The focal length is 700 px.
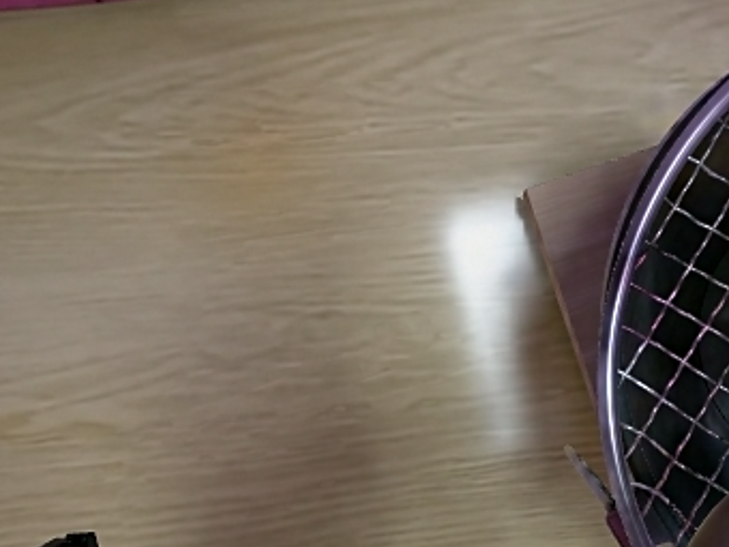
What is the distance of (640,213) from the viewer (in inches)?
8.21

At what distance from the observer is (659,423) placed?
26.2cm

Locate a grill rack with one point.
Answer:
(635, 522)

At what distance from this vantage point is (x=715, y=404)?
11.35 inches

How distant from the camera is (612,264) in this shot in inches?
9.30

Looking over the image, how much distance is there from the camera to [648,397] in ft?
0.859

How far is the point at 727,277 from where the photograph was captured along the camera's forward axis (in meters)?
0.290

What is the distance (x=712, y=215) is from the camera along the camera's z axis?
0.927 feet
